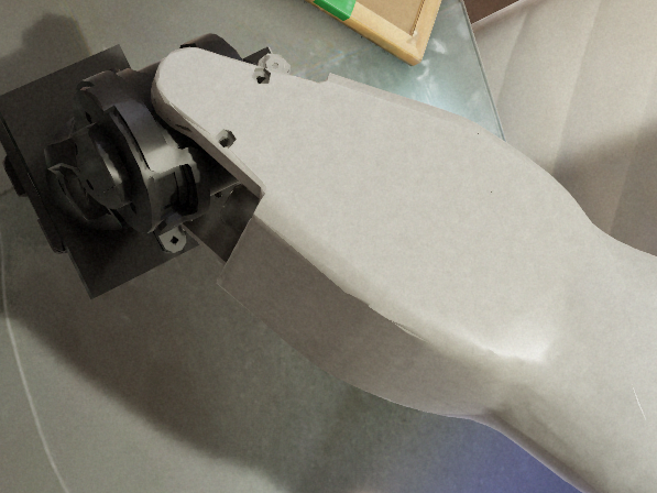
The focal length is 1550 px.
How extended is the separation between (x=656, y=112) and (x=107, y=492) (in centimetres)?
45.0

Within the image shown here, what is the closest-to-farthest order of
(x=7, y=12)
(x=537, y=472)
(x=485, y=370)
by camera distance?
(x=485, y=370), (x=7, y=12), (x=537, y=472)

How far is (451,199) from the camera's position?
58.1cm

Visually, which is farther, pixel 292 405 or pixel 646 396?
pixel 292 405

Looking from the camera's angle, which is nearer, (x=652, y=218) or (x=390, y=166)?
(x=390, y=166)

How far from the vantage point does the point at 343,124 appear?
581mm

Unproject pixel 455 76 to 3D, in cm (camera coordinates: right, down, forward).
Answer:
(8.4, -11.3, 102.5)

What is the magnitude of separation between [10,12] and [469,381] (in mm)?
410

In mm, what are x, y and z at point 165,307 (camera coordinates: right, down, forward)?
(-93, 35, 889)

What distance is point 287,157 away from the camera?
570mm

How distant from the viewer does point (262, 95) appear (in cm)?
57.7

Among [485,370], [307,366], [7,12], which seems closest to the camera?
[485,370]

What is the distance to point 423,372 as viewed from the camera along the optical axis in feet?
1.94

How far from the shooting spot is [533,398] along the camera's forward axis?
1.920 feet

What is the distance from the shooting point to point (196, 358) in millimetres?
894

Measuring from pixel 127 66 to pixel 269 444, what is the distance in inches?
10.77

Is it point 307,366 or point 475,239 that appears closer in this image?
point 475,239

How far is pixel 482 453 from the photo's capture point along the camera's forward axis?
98.5cm

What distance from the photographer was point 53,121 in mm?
717

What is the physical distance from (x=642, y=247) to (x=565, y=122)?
0.337 feet

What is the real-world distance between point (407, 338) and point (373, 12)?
0.45 m

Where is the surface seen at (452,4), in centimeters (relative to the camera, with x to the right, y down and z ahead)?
(8.4, -16.2, 103.4)

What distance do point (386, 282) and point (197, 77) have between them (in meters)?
0.10
